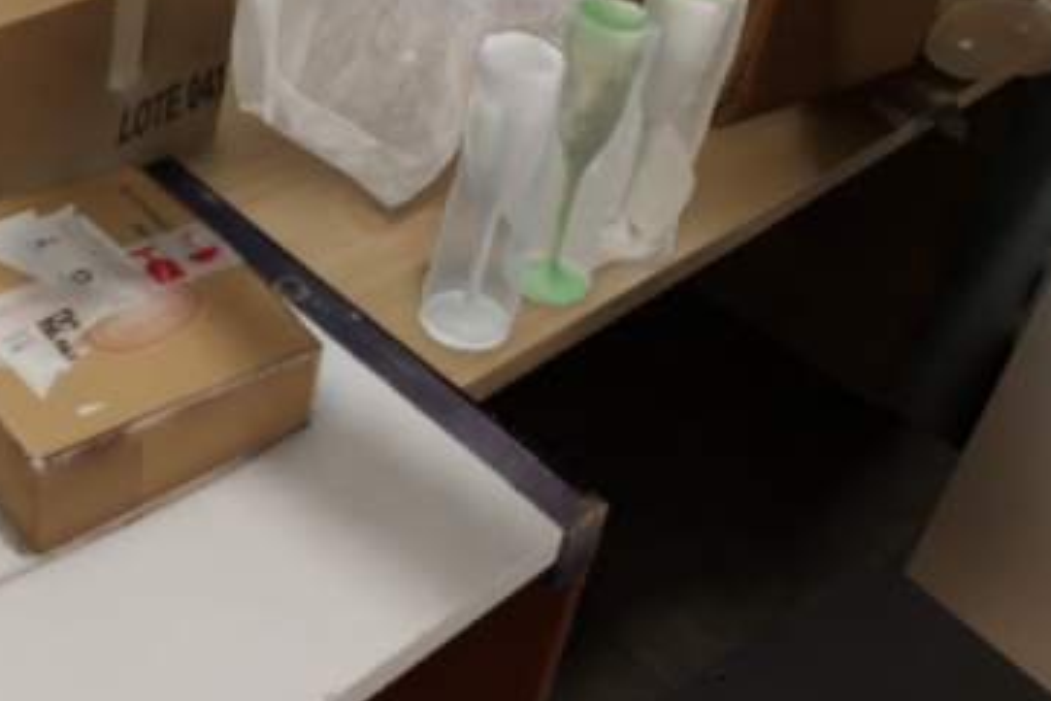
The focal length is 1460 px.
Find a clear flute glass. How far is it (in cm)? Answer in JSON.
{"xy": [519, 94], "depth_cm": 84.6}
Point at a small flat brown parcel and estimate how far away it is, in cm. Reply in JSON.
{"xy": [13, 312], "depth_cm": 80.0}
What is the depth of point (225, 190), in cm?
106.6
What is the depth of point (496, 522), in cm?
82.5
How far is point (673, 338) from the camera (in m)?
2.325
